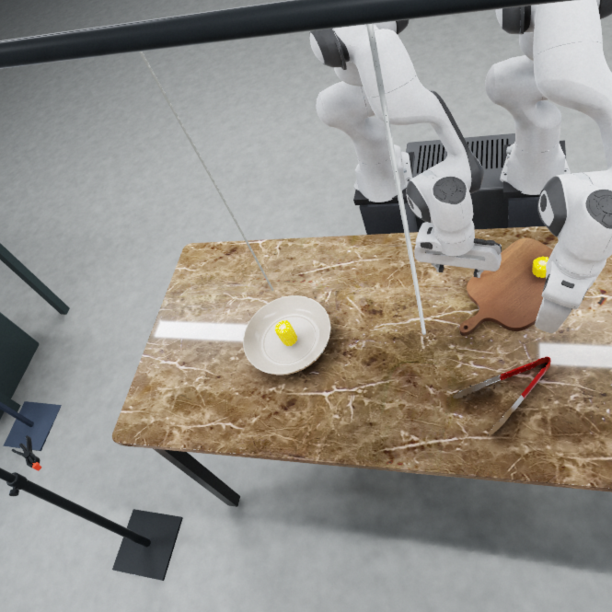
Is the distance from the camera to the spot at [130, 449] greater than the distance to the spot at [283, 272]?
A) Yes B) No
A
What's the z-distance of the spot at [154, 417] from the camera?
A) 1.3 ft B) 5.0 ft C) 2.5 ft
B
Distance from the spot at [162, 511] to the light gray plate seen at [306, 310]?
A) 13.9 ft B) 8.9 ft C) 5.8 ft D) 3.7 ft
D
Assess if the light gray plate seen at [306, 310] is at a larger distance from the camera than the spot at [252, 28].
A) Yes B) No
A
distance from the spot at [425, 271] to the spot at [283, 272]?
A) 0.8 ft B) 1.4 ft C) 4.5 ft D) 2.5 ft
B
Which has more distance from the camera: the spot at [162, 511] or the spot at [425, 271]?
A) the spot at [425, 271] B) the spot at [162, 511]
B
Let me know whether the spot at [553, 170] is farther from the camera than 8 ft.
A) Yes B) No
B
